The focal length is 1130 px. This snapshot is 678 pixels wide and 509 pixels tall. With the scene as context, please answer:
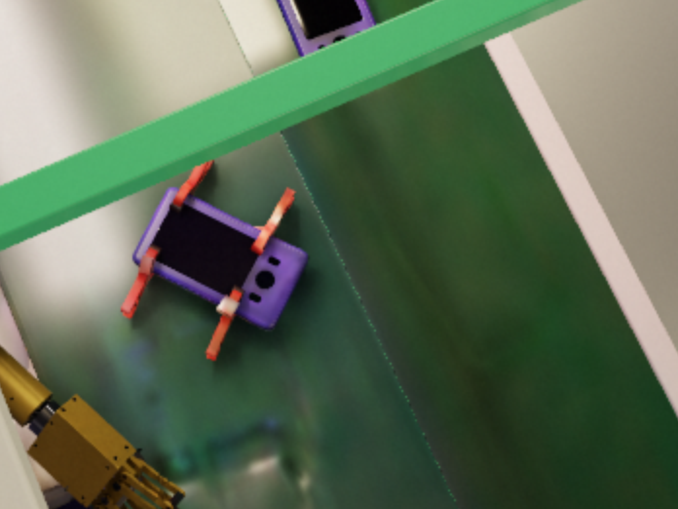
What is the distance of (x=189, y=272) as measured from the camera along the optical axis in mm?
1398

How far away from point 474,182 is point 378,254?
15.9 cm

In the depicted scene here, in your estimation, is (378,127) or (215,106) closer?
(215,106)

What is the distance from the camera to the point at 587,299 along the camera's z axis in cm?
147.5

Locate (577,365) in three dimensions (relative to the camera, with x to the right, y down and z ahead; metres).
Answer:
(0.299, 0.140, 1.457)

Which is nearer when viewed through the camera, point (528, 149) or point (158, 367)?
point (158, 367)

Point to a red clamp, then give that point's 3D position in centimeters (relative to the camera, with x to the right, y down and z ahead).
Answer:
(149, 262), at (-23.4, 1.0, 137.7)

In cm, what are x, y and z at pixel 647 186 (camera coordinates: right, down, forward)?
(25.7, -5.7, 97.0)

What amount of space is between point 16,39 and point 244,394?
1.851 feet

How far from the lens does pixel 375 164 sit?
1486 millimetres

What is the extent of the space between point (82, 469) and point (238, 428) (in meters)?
0.240

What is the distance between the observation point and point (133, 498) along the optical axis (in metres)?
1.219

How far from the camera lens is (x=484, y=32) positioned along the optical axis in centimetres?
55.4

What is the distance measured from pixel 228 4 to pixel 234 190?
0.846 ft

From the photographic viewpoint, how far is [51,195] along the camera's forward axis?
1.697 ft

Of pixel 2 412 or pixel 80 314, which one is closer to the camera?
pixel 2 412

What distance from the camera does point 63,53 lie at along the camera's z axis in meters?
1.480

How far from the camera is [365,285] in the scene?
145.4 centimetres
